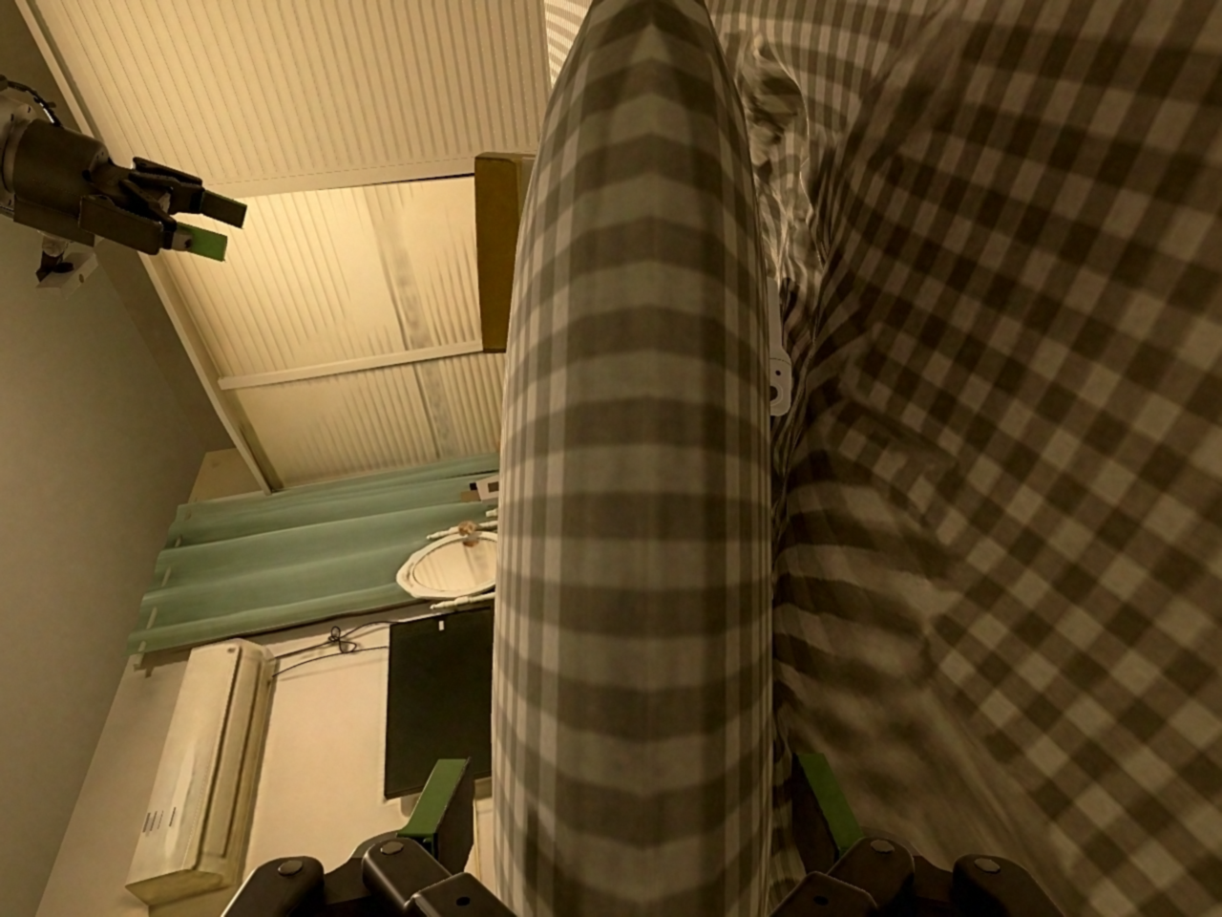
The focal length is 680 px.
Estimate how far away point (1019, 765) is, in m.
0.221
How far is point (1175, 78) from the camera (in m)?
0.165
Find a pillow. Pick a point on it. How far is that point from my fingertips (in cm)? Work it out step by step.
Where the fingertips would meet: pixel (629, 781), depth ≈ 19.6 cm
Pillow: pixel (600, 416), depth ≈ 15.8 cm
Ahead = object depth - fingertip depth = 15.8 - 19.6 = -3.8 cm
Right of the fingertips ≈ -0.8 cm
Down from the fingertips ≈ -10.3 cm
Total distance = √(ahead² + right² + down²) = √((-3.8)² + (-0.8)² + (-10.3)²) = 11.0 cm
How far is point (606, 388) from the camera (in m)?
0.158
